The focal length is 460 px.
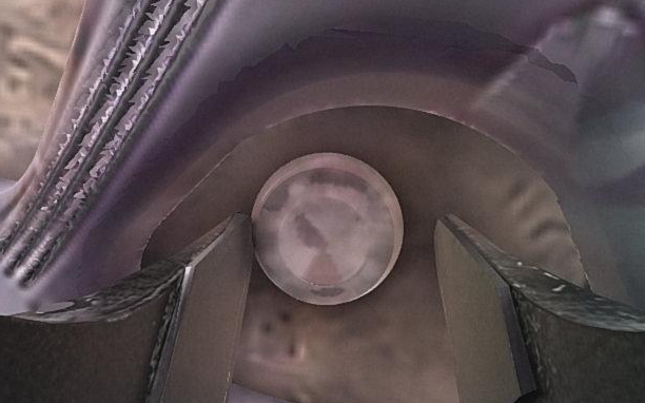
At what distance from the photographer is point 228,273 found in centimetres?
12.2

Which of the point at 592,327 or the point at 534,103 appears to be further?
the point at 534,103

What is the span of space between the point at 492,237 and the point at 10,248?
0.468ft

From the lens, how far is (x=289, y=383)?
0.530 ft

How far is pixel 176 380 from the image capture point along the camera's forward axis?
8.8cm

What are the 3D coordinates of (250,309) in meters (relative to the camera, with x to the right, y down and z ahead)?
(-0.025, 0.037, 0.159)

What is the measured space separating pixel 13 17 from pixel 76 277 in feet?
0.303

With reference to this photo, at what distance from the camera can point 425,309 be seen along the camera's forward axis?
0.514 feet

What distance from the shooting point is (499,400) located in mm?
90

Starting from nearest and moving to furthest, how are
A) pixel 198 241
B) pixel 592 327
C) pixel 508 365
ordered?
pixel 592 327 < pixel 508 365 < pixel 198 241

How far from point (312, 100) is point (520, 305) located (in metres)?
0.061

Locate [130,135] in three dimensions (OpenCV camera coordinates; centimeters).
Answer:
(-4.1, -1.4, 9.9)

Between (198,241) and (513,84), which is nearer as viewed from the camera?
(513,84)

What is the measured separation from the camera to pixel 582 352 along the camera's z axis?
0.063 meters

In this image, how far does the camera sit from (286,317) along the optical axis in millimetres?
159

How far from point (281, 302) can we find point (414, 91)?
90 mm

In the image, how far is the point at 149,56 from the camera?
0.089 metres
